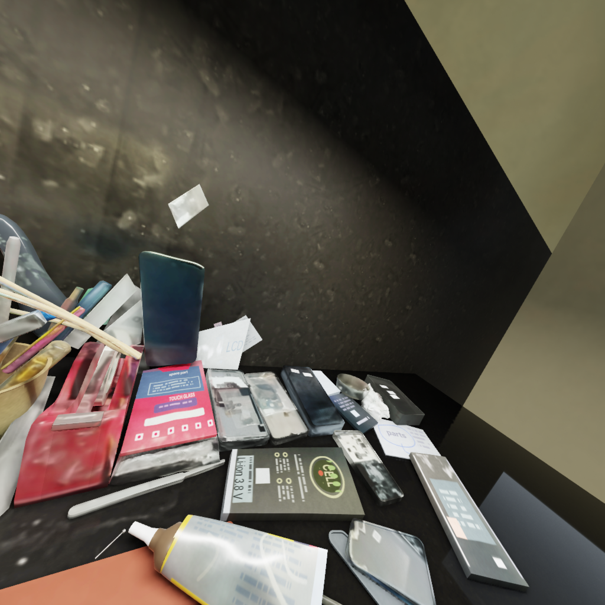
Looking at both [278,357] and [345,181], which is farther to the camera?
[278,357]

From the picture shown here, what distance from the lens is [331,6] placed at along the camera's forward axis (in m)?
0.351

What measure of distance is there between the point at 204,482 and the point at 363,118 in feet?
2.195

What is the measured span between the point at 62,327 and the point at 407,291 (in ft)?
2.530

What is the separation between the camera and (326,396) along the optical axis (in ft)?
1.545

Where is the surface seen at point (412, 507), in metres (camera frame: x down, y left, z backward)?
(0.305, -0.163, -0.313)

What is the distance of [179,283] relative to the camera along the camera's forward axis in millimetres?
322

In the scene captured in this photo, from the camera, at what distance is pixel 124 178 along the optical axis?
0.308 m

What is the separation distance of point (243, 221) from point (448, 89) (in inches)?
23.49

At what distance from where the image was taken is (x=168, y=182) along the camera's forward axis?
0.332m

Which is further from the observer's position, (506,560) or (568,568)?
(568,568)

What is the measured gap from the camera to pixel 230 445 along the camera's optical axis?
0.962 ft

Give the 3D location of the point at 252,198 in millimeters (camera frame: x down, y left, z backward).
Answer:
(-195, 93, -394)

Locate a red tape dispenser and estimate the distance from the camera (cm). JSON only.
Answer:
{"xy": [94, 431], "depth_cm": 19.7}

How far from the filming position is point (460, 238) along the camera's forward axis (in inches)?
28.95

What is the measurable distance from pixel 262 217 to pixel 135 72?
0.238 meters

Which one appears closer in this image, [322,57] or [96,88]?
[96,88]

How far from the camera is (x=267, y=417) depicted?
1.202 feet
